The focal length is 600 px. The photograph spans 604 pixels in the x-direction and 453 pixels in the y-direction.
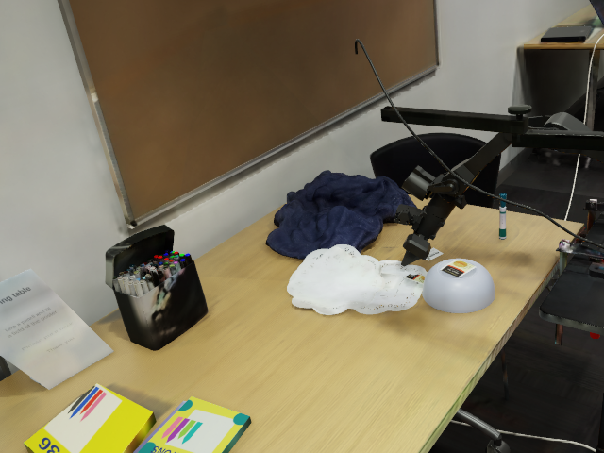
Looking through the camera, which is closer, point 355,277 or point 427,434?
point 427,434

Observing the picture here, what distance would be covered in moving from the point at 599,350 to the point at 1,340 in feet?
6.664

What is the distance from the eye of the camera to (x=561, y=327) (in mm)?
1287

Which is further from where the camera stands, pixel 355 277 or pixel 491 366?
pixel 491 366

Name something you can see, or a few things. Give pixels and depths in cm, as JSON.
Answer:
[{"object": "sign", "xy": [60, 340], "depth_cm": 133.0}, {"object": "navy blue cloth", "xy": [364, 212], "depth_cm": 187.1}, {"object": "doily", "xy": [324, 293], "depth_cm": 150.9}, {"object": "grey bowl", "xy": [470, 291], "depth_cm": 135.2}]

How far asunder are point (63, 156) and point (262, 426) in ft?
2.648

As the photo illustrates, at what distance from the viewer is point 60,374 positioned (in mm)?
1337

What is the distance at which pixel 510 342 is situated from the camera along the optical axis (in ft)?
7.772

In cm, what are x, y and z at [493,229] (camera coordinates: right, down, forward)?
(54.1, 0.9, 169.1)

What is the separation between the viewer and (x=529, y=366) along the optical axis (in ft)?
7.319

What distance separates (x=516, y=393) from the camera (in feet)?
6.964

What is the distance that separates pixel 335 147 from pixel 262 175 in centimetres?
41.0

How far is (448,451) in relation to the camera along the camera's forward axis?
76.33 inches

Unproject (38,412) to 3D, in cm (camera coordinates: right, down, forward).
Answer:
(-55.7, 39.3, 126.1)

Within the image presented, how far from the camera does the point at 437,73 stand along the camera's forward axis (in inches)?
110.64

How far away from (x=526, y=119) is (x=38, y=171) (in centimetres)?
108.7

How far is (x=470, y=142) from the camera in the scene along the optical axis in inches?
85.80

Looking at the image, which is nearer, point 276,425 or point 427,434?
point 427,434
